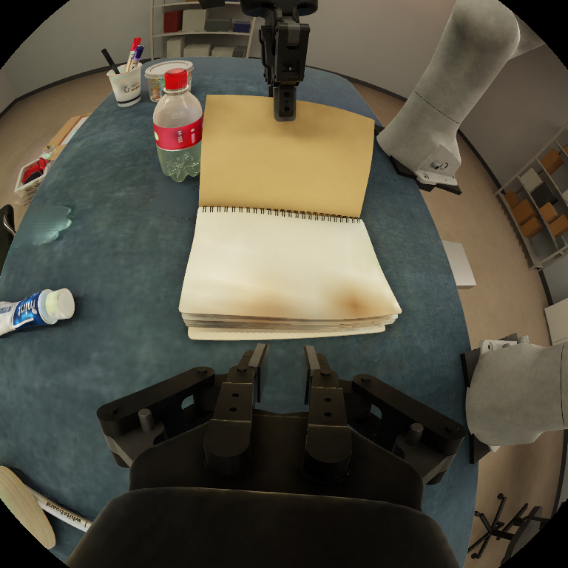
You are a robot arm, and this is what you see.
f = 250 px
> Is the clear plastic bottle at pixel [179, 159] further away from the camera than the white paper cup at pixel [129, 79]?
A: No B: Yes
A
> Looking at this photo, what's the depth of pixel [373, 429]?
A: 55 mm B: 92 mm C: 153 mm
B
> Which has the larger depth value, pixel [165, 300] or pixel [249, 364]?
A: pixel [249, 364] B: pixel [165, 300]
B
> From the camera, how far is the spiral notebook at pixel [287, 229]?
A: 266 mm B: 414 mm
A
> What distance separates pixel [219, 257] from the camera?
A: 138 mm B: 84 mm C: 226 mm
C
